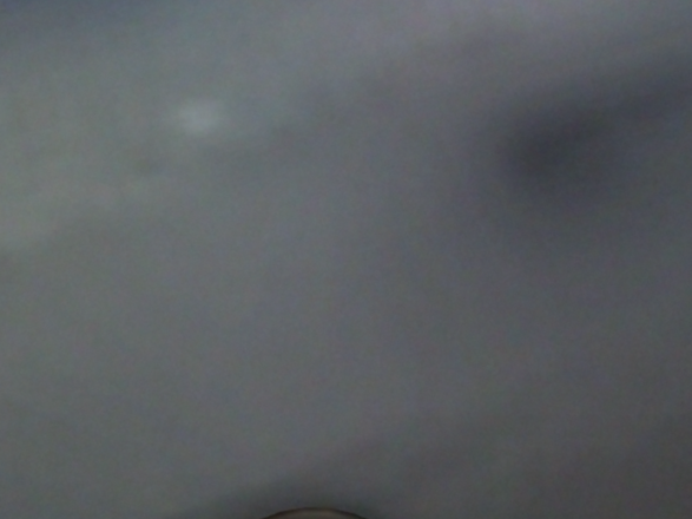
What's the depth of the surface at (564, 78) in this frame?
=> 0.144 meters
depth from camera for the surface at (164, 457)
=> 0.127 meters
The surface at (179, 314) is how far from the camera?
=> 0.133 meters
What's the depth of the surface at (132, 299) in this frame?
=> 0.133 meters
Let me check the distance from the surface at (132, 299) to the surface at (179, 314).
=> 0.006 meters
